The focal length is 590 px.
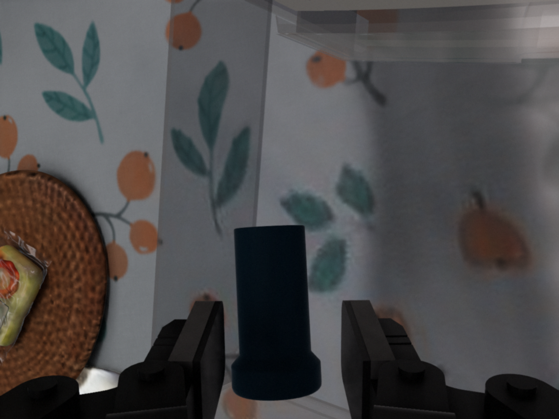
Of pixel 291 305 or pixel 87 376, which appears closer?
pixel 291 305

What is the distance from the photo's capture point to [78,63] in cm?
35.1

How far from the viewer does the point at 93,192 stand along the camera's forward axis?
13.66 inches

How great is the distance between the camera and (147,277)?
325mm

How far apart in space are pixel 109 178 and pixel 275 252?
0.651ft

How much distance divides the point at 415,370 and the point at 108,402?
0.189 ft

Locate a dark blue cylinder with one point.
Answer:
(277, 370)

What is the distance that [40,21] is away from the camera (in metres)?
0.369

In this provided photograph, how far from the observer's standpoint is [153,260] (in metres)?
0.323

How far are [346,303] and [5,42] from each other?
13.25 inches

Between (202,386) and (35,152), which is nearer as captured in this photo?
(202,386)

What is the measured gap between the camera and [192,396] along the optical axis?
0.119m

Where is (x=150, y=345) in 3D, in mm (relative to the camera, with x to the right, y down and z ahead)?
(-71, 75, 326)

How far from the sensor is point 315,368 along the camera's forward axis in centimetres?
17.0

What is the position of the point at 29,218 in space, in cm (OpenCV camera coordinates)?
(-15.0, 0.5, 35.6)

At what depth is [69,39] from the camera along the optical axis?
0.355 m

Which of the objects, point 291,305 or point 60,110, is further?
point 60,110

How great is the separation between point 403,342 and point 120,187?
23.6cm
